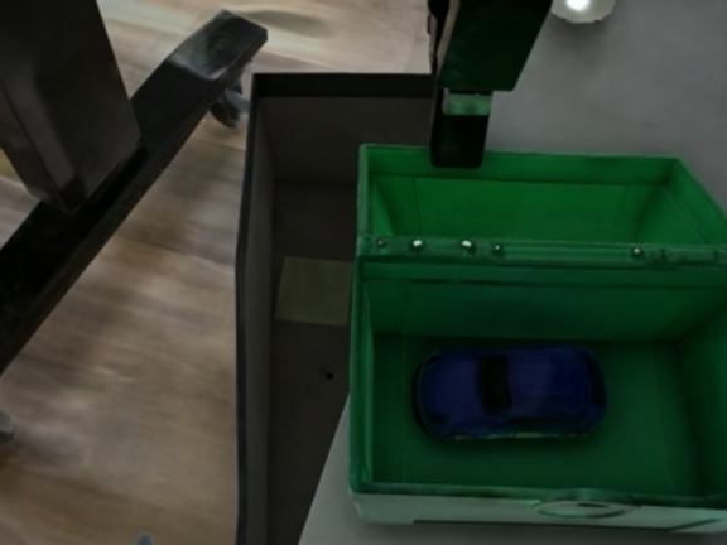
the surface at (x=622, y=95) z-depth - 0.360 m
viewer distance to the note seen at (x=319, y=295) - 0.526 m
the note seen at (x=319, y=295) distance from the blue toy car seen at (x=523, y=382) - 0.279 m
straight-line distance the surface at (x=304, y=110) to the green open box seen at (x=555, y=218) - 0.232 m
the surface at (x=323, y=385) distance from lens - 0.499 m
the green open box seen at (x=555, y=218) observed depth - 0.324 m
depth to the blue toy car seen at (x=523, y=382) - 0.262 m
